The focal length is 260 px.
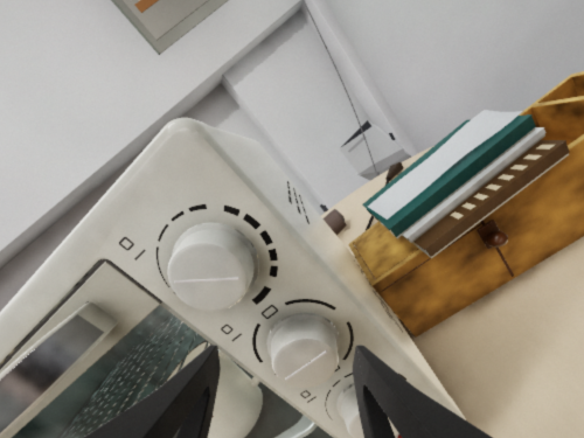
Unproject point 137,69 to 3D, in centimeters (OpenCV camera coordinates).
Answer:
(-69.4, -63.7, 135.2)

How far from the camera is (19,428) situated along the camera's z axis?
140 millimetres

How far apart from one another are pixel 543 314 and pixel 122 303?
311 millimetres

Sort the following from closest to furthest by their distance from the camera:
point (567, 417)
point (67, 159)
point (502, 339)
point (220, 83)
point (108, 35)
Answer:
point (567, 417) → point (502, 339) → point (67, 159) → point (108, 35) → point (220, 83)

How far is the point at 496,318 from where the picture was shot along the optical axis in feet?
0.75

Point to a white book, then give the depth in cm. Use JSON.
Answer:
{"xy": [419, 226], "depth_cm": 24.1}

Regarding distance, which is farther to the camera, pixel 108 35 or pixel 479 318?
pixel 108 35

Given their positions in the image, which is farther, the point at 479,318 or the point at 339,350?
the point at 479,318

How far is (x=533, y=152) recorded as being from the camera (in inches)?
8.99

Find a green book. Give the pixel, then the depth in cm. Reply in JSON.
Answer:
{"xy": [449, 182], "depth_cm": 24.1}

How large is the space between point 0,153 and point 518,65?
83.65 inches

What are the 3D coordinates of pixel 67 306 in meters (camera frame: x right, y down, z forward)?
(-0.108, 0.045, 0.123)

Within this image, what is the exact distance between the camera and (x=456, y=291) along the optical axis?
0.25 m

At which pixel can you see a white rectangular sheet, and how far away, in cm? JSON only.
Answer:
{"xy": [394, 202], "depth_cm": 28.3}

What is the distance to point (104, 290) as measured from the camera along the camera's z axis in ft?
0.40

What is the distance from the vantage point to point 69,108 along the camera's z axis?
4.124 ft

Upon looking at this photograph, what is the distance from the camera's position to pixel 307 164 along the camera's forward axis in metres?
1.69

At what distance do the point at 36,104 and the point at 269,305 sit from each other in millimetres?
1590

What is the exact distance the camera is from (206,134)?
0.363 feet
